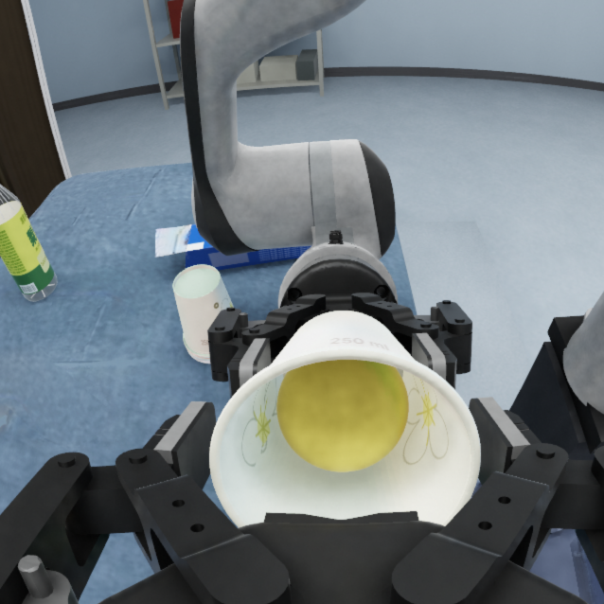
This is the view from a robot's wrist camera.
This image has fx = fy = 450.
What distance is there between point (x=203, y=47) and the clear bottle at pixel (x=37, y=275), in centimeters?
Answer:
Just about 48.4 centimeters.
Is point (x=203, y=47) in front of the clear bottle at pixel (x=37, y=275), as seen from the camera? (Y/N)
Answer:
Y.
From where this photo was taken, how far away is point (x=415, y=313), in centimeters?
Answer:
Depth: 54.4 centimeters.
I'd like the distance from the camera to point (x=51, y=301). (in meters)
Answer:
Around 0.610 meters.
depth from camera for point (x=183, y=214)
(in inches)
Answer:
Roughly 29.0 inches.
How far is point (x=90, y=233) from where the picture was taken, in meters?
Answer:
Roughly 0.725 meters.
